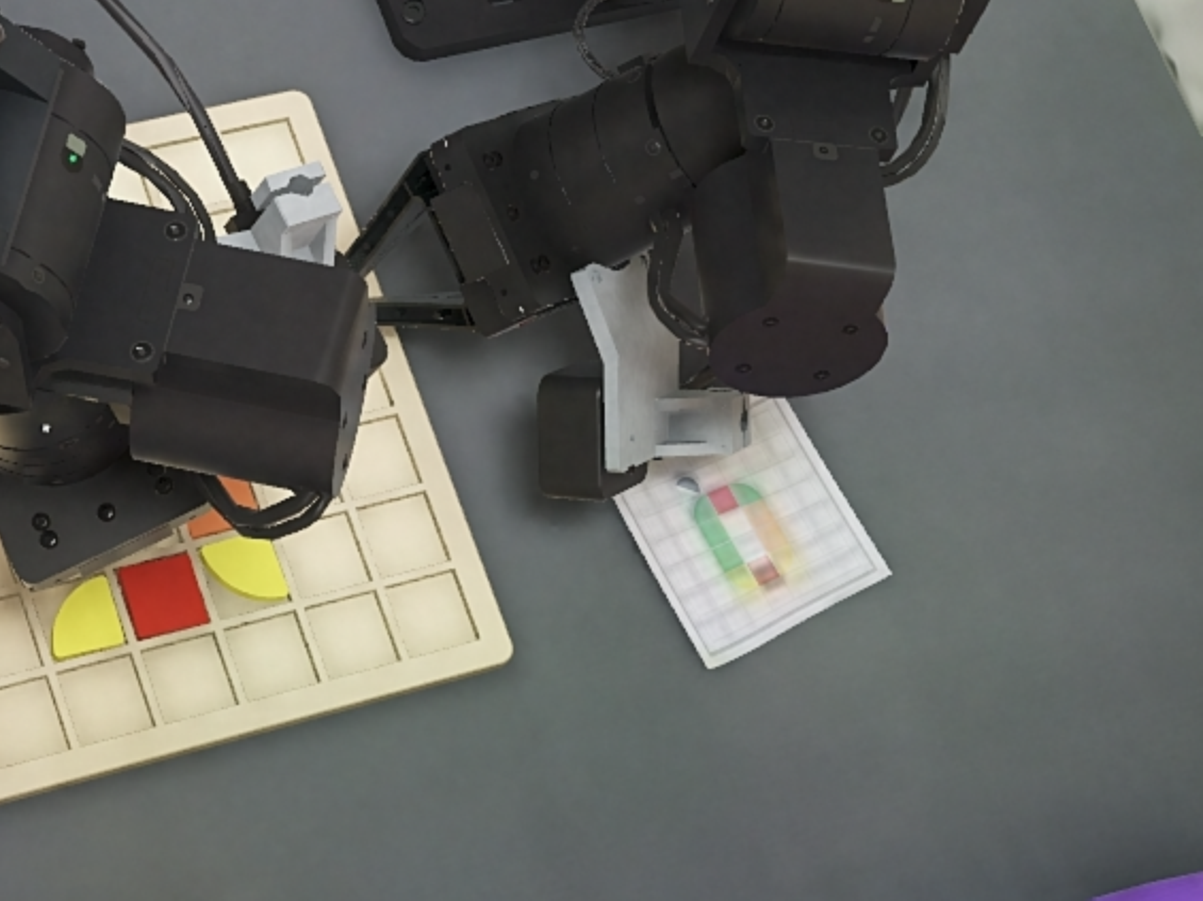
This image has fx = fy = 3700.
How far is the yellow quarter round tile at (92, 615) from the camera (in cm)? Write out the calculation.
Actual size ≈ 2.2 cm
Edge pixels: (53, 625), (117, 609)
Size in pixels = √((117 - 53)² + (625 - 609)²) = 66 px
Depth = focal length × actual size / size in pixels = 3700 × 2.2 / 66 = 123.3 cm
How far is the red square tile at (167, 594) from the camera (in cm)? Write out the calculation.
Actual size ≈ 2.6 cm
Edge pixels: (126, 605), (199, 587)
Size in pixels = √((199 - 126)² + (605 - 587)²) = 75 px
Depth = focal length × actual size / size in pixels = 3700 × 2.6 / 75 = 128.3 cm
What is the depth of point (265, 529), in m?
1.034
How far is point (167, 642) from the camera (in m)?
1.233
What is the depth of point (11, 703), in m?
1.214
